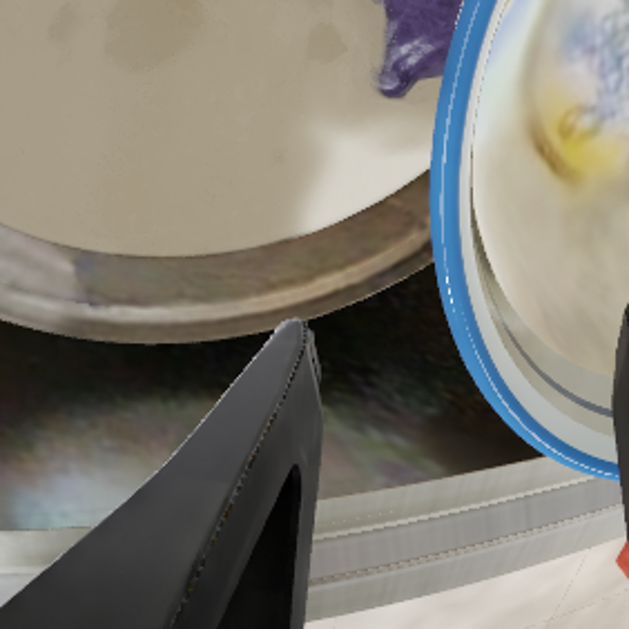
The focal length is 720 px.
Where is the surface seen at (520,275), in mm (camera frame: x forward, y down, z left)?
(196, -11, -58)

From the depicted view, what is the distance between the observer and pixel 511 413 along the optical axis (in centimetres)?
15.1

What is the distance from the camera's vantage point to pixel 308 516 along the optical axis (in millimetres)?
95

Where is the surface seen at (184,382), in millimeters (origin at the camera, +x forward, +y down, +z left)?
(298, 29, 55)

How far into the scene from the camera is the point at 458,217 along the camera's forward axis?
125 millimetres

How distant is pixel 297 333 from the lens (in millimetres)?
94

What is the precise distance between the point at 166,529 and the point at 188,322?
0.237m

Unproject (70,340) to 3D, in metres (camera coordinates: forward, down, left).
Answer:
(0.308, 0.014, 0.109)

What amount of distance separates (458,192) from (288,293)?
0.605 ft

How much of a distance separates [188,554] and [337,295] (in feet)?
0.825

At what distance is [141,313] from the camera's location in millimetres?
288

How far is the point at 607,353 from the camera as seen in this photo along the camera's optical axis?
0.654 ft

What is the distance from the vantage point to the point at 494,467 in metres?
0.277

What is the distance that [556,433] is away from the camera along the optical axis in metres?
0.161

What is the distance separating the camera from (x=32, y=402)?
0.896 ft
